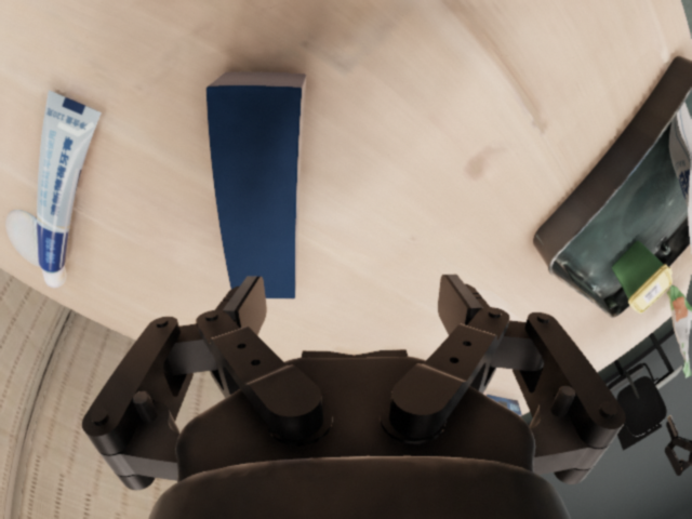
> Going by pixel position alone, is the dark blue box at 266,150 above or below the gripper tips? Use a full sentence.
The dark blue box at 266,150 appears above the gripper tips in the image.
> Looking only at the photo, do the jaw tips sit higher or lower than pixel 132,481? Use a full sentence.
In the photo, the jaw tips appear higher than pixel 132,481.
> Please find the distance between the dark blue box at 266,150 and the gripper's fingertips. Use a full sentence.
The distance separating the dark blue box at 266,150 from the fingertips is 3.5 in.
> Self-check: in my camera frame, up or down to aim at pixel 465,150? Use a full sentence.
Pointing the TCP at pixel 465,150 means moving it in the image up.
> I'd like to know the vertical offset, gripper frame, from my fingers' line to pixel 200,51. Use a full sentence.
The up/down offset of pixel 200,51 from the tool axis, in the tool frame, is 5.2 in up.
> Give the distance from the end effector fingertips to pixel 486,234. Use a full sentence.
The gap from the gripper tips to pixel 486,234 is around 6.7 in.
